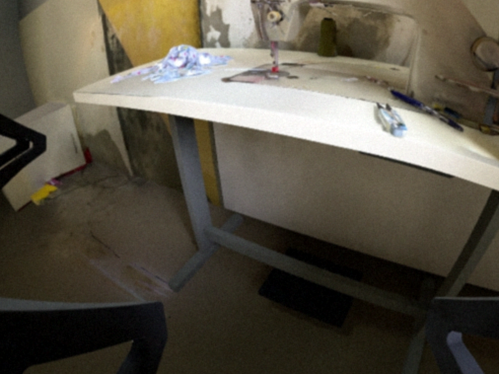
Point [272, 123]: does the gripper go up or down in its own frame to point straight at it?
up
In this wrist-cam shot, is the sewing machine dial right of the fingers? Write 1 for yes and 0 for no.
1
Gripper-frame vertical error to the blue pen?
13.3 centimeters up
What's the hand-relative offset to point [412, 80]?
20.1 centimeters right, 19.6 centimeters up and 33.4 centimeters forward
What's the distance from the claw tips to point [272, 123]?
32.4 centimeters
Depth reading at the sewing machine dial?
30.3 centimeters
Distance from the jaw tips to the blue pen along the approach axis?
29.0 centimeters
